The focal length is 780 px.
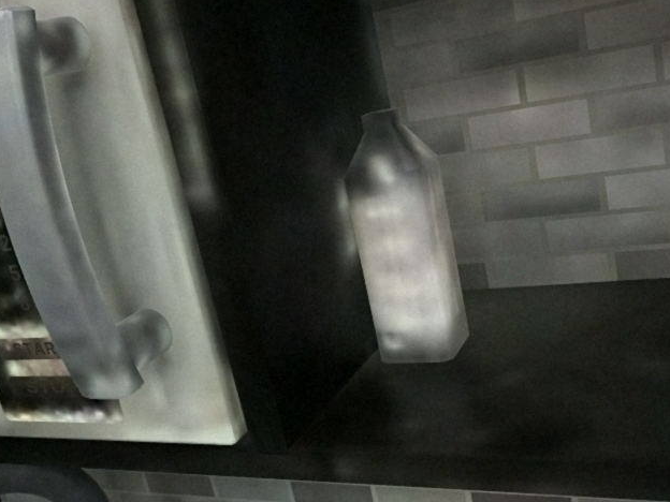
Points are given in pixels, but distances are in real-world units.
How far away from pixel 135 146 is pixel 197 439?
0.277 ft

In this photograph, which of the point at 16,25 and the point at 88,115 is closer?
the point at 16,25

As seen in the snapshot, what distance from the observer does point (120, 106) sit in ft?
0.65

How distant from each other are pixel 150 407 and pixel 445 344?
9.1cm

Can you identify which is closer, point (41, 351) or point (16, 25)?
point (16, 25)

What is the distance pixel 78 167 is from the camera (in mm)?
210

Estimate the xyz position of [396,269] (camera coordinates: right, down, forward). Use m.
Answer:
(0.019, 0.006, 0.242)

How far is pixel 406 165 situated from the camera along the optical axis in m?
0.23

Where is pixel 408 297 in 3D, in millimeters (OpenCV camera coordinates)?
(23, 14, 243)

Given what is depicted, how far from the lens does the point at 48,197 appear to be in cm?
17.9

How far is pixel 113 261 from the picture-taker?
0.21 m

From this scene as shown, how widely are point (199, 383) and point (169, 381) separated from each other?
1.0cm

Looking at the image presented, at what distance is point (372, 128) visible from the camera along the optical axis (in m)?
0.24

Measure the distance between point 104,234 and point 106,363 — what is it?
0.04m

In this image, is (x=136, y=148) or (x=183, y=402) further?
(x=183, y=402)

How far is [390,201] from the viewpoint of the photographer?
0.774 ft

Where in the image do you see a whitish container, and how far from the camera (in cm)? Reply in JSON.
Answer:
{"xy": [377, 171], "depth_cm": 23.6}

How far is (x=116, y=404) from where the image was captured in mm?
233
